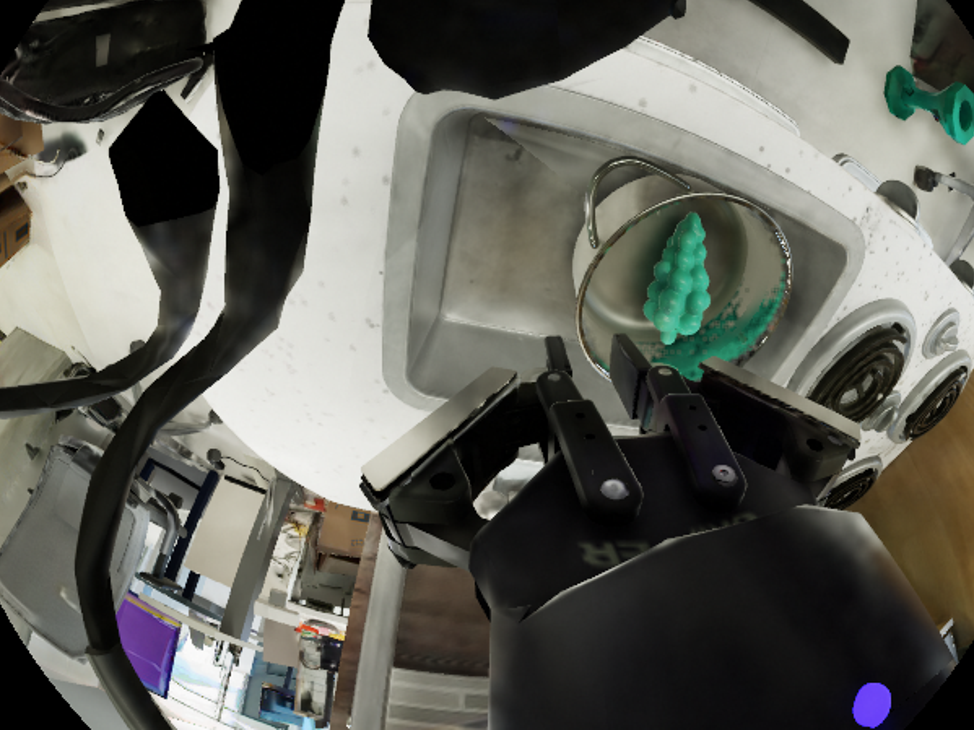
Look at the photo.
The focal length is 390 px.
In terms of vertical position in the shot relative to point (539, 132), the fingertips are further down.
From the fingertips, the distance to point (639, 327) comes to 4.5 inches.
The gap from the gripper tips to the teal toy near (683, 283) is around 3.3 inches.
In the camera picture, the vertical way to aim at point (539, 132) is up.
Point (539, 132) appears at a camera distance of 7.4 inches.
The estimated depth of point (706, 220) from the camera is 8.4 inches.
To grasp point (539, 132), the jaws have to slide left.
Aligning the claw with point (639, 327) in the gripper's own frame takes 2.4 inches right and 0.9 inches down.
